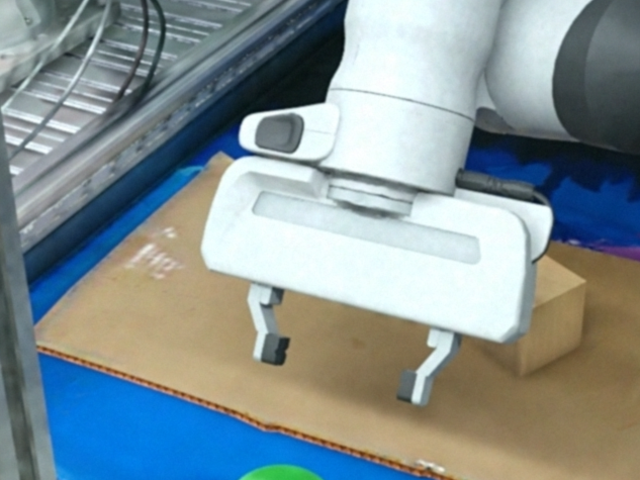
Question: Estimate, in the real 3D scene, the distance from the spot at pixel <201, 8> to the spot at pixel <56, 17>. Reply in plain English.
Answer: The real-world distance between the spot at pixel <201, 8> and the spot at pixel <56, 17> is approximately 0.17 meters.

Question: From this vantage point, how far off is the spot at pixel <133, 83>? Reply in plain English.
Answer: Seen from the camera, the spot at pixel <133, 83> lies at a depth of 1.29 meters.

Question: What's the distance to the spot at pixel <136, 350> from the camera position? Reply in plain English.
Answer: The spot at pixel <136, 350> lies at roughly 1.01 meters from the camera.

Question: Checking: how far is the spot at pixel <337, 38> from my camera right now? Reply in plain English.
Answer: In this image, the depth of the spot at pixel <337, 38> is roughly 1.46 meters.

